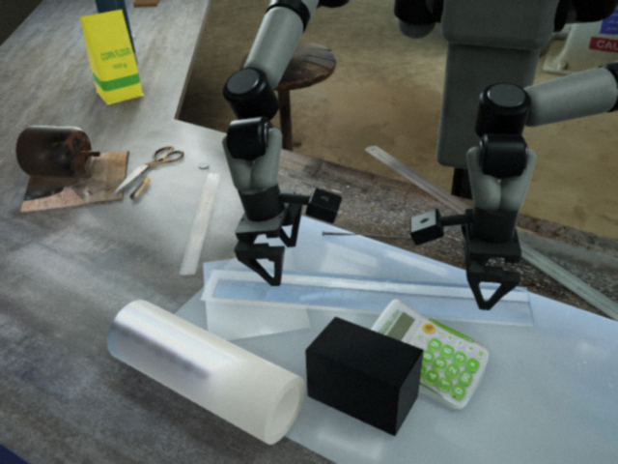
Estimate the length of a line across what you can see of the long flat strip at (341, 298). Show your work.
Physical span ≈ 47.0 cm
Edges: (213, 291), (530, 310)
Span in pixels = √((530 − 213)² + (310 − 291)²) = 318 px
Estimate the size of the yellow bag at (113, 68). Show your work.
Physical span ≈ 20.6 cm
Edges: (100, 13), (122, 101)
Span in pixels = √((122 − 100)² + (101 − 13)²) = 91 px
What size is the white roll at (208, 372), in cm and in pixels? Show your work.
Physical span ≈ 26.7 cm
Edges: (111, 323), (296, 416)
Span in pixels = √((296 − 111)² + (416 − 323)²) = 207 px
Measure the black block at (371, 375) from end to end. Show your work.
Physical span ≈ 15.4 cm
Edges: (308, 346), (418, 397)
Span in pixels = √((418 − 308)² + (397 − 346)²) = 121 px
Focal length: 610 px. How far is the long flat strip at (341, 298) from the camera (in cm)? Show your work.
Depth = focal length × physical span ÷ span in pixels = 610 × 47.0 ÷ 318 = 90.2 cm
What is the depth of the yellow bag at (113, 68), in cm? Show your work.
Depth = focal length × physical span ÷ span in pixels = 610 × 20.6 ÷ 91 = 138.1 cm
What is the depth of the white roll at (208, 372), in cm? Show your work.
Depth = focal length × physical span ÷ span in pixels = 610 × 26.7 ÷ 207 = 78.7 cm
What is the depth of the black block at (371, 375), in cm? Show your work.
Depth = focal length × physical span ÷ span in pixels = 610 × 15.4 ÷ 121 = 77.6 cm
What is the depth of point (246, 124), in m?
0.811
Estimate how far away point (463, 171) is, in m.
1.439
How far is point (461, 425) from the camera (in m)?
0.737
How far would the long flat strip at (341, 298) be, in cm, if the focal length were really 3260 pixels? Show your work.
Depth = focal length × physical span ÷ span in pixels = 3260 × 47.0 ÷ 318 = 481.8 cm
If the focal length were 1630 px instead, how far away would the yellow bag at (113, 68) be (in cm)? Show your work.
Depth = focal length × physical span ÷ span in pixels = 1630 × 20.6 ÷ 91 = 369.0 cm
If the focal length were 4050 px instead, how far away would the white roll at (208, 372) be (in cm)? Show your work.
Depth = focal length × physical span ÷ span in pixels = 4050 × 26.7 ÷ 207 = 522.4 cm
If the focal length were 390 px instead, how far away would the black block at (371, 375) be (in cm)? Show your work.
Depth = focal length × physical span ÷ span in pixels = 390 × 15.4 ÷ 121 = 49.6 cm
